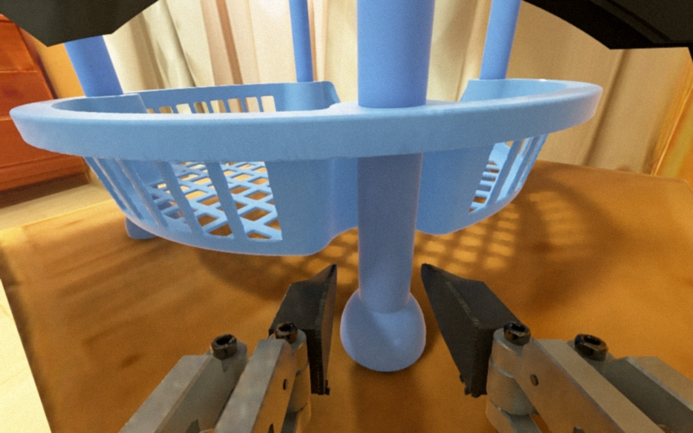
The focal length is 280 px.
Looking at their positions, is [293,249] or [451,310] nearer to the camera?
[451,310]

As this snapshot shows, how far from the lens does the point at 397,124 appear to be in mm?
73

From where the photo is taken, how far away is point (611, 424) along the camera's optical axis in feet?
0.120

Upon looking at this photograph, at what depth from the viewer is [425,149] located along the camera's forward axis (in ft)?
0.254

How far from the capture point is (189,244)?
12.2 cm

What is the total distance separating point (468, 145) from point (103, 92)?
0.227 metres

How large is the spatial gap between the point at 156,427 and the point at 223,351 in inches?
0.85

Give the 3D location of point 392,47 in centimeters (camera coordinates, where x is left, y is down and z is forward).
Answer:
(-1.2, -4.4, 7.3)

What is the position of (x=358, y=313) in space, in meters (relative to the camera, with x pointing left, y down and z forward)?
(-0.005, 0.042, 0.120)

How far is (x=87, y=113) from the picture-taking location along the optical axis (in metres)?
0.092

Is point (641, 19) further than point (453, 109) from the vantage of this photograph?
No

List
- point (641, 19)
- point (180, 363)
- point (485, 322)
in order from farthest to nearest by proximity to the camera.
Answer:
point (485, 322)
point (180, 363)
point (641, 19)

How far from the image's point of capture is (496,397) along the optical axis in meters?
0.065

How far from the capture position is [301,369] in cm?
6.4

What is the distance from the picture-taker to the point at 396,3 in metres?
0.068

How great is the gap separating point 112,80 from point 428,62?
21.3 cm

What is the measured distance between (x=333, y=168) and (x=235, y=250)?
0.053 metres
